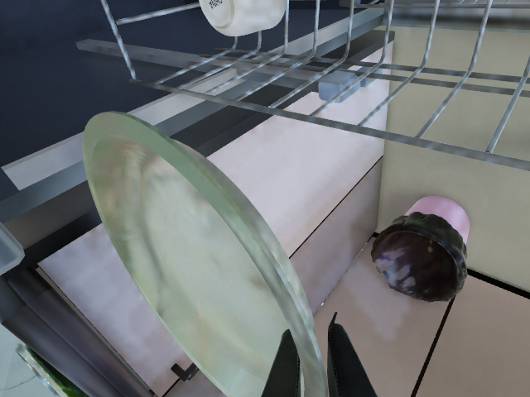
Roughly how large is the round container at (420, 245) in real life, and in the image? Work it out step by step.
Actual size ≈ 28.2 cm
Edge pixels: (417, 299), (422, 197)
Size in pixels = √((422 - 417)² + (299 - 197)²) = 102 px
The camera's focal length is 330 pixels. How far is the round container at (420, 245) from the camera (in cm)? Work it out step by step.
Distance from the camera = focal length × actual size / size in pixels = 330 × 28.2 / 102 = 91.2 cm
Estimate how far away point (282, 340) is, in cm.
9.2
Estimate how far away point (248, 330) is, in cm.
13.1
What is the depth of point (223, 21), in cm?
30.8
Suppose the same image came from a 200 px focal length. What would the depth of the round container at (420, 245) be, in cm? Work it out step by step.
Distance from the camera = focal length × actual size / size in pixels = 200 × 28.2 / 102 = 55.3 cm
